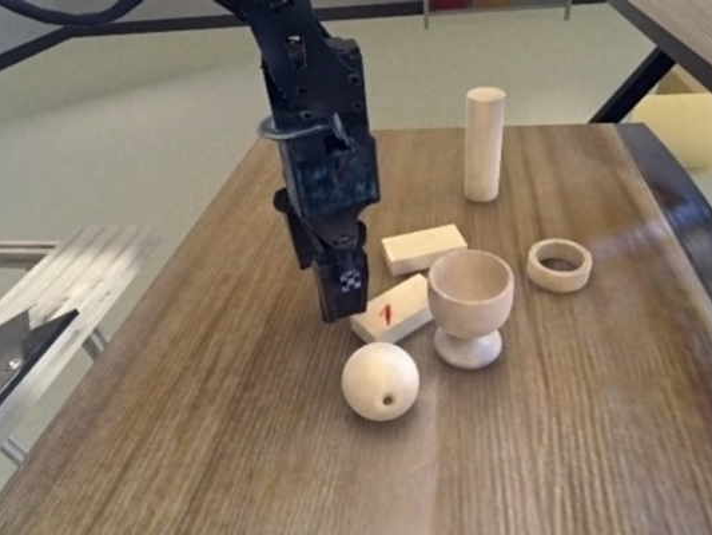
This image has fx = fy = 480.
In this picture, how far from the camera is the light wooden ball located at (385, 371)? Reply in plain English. The distance from the camera to the light wooden ball located at (385, 371) is 24.4 centimetres.
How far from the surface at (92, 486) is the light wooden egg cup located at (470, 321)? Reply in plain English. The distance from the light wooden egg cup located at (470, 321) to the surface at (92, 486) is 21.9 centimetres.
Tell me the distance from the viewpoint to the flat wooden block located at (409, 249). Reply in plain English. The depth at the flat wooden block located at (409, 249) is 35.9 centimetres.
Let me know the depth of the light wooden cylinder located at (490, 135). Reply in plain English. The depth of the light wooden cylinder located at (490, 135) is 38.2 centimetres.
